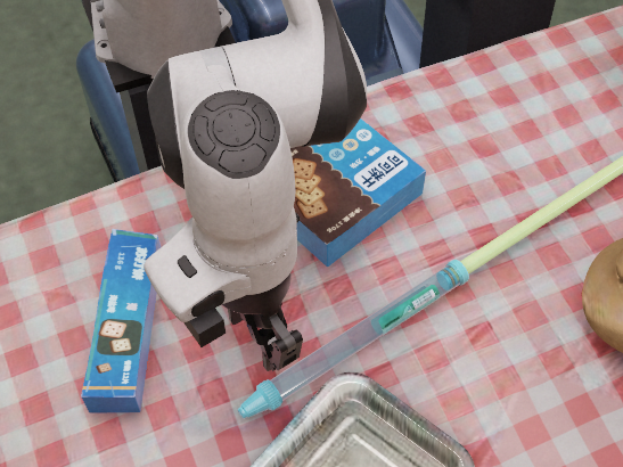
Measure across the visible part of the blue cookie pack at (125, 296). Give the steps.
Real size ≈ 21.0 cm
Edges: (109, 412), (135, 232)
Apparent size = √((135 - 109)² + (412 - 232)²) = 182 px
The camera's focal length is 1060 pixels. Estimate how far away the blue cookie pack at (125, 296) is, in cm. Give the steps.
Depth = focal length × real size / apparent size = 1060 × 21.0 / 182 = 122.3 cm
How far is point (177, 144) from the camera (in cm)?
83.8
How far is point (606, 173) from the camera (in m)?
1.294
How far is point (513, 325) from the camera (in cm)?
120.7
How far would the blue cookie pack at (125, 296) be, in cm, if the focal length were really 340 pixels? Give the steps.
Depth = focal length × real size / apparent size = 340 × 21.0 / 182 = 39.2 cm
